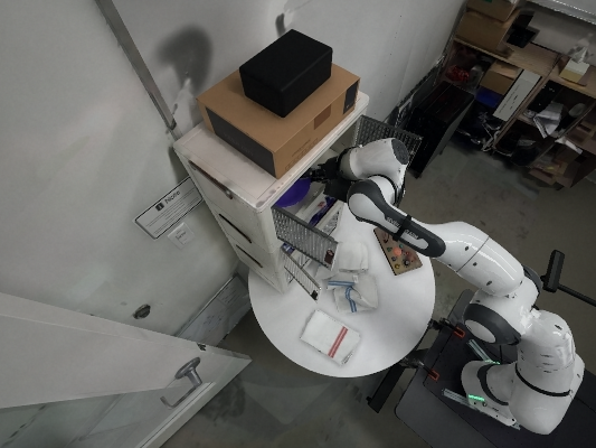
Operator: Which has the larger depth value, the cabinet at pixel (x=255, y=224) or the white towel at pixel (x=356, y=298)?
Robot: I'd go with the white towel.
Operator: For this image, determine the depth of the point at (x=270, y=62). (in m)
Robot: Close to 0.61 m.
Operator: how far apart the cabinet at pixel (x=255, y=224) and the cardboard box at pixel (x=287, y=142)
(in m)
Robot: Around 0.24 m, point to point.
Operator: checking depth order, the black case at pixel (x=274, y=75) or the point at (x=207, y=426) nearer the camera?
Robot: Looks like the black case at pixel (x=274, y=75).
